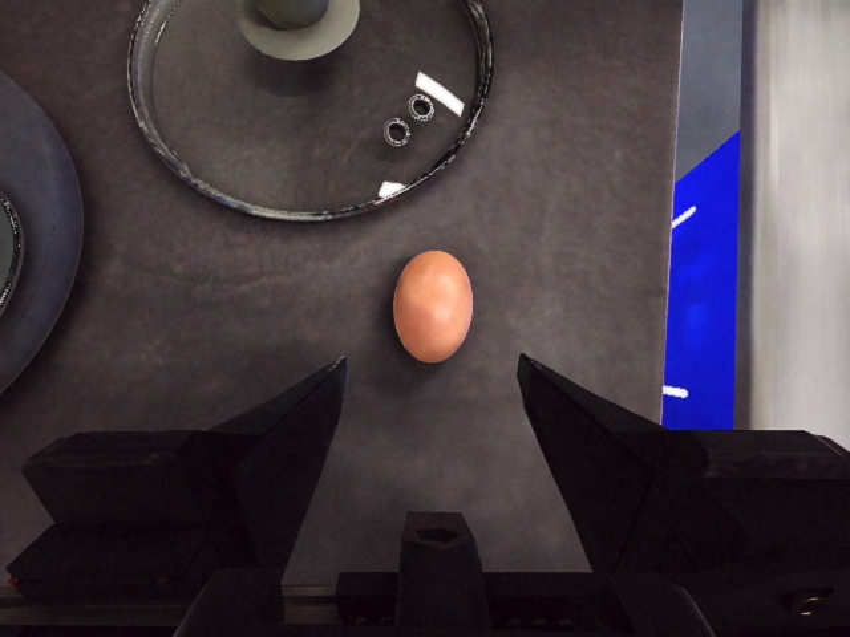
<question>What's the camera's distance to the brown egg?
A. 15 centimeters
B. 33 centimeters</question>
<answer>A.</answer>
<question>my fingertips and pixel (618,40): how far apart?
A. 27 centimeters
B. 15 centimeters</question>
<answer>A.</answer>
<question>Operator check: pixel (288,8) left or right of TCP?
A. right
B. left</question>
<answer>B.</answer>
